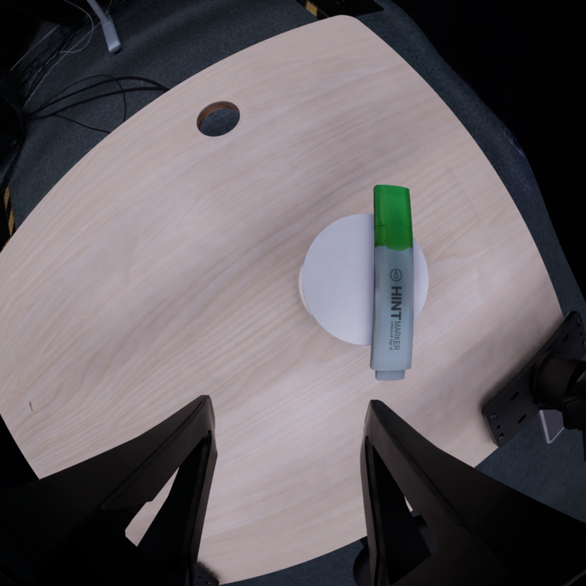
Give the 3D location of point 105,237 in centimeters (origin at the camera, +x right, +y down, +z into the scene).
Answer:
(-20.7, -6.2, 27.3)

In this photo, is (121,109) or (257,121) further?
(121,109)

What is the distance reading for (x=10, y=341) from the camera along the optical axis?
0.27 m

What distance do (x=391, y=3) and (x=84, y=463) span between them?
178.0 cm

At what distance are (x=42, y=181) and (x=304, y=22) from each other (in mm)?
1344

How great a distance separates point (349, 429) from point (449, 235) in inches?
8.90

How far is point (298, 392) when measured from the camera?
272 mm

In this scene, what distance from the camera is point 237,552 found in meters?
0.27

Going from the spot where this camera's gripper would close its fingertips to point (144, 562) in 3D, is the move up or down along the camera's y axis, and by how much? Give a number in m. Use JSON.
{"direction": "down", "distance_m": 0.017}

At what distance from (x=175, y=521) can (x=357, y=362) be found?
232mm

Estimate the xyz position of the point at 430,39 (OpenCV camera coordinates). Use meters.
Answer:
(0.627, -1.153, 0.864)

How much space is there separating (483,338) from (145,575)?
337 millimetres

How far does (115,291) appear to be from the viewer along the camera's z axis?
27.3 cm

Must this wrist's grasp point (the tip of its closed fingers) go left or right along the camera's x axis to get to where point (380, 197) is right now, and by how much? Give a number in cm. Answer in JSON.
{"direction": "right", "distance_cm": 5.5}

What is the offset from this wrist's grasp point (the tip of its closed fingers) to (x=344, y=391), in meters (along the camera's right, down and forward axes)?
(0.053, 0.056, 0.181)

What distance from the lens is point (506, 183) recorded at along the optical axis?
0.88m

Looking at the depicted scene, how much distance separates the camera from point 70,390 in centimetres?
27.4

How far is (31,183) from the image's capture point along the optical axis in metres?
0.89

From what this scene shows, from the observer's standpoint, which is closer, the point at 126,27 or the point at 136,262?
the point at 136,262

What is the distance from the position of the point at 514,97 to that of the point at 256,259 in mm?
1265

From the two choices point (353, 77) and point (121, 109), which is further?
point (121, 109)

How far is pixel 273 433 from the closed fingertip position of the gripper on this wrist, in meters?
0.21

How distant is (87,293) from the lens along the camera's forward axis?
0.896 feet

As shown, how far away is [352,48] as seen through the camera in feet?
0.89

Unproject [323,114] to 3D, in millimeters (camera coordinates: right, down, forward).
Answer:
(33, -191, 271)
